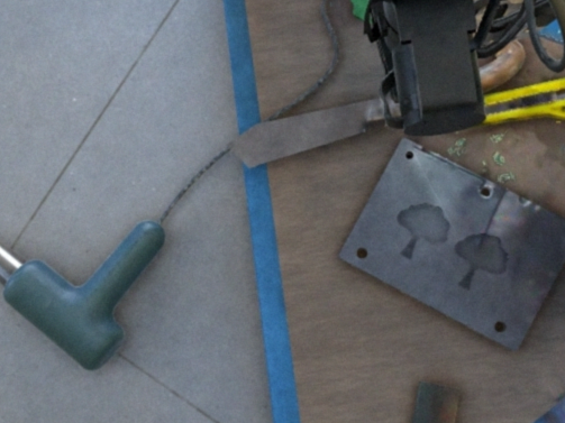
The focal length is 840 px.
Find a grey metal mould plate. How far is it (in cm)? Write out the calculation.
Location: (517, 255)
Edges: (370, 195), (549, 290)
Apparent span = √((549 - 370)² + (290 - 195)²) = 203 px
Actual span ≈ 20.0 cm
Distance = focal length · actual span / apparent span = 840 · 20.0 / 203 = 82.8 cm
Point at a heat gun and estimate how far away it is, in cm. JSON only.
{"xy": [32, 285], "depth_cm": 89.4}
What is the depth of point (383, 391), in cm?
85.7
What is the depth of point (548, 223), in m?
0.837
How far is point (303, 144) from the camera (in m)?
0.856
